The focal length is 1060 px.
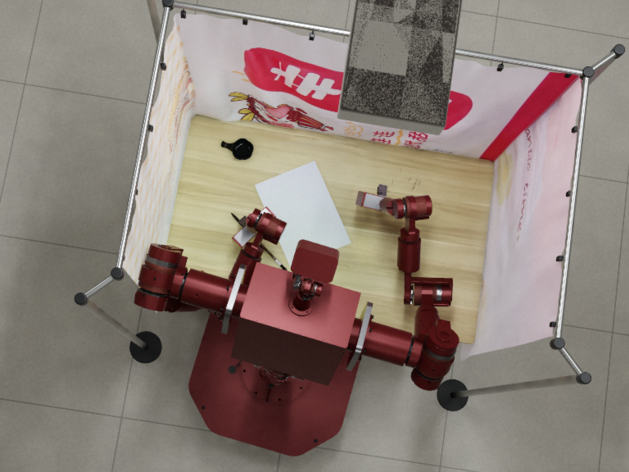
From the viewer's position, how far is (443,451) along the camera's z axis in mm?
3967

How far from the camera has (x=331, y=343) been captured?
268.4cm

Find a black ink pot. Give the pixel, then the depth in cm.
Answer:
(242, 152), 335.1 cm

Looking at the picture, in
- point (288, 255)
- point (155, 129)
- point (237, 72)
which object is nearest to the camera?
point (155, 129)

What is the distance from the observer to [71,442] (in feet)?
12.750

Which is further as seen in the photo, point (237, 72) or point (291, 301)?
point (237, 72)

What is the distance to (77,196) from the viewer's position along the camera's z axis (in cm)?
404.6

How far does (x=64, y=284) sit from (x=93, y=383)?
0.387 m

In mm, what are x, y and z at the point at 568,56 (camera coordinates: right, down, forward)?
(1028, -727, 4272)

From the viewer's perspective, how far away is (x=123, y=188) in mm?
4062

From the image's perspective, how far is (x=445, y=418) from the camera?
13.088ft

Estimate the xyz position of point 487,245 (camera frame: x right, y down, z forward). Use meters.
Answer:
(0.547, 0.030, 3.340)

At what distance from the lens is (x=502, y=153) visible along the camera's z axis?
328.9 cm

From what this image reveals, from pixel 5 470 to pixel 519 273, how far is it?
2079 millimetres

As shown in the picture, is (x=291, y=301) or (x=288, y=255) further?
(x=288, y=255)

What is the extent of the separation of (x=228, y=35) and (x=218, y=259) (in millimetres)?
841

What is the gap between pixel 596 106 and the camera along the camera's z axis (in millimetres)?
4242

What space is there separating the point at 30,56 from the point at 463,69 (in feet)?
6.926
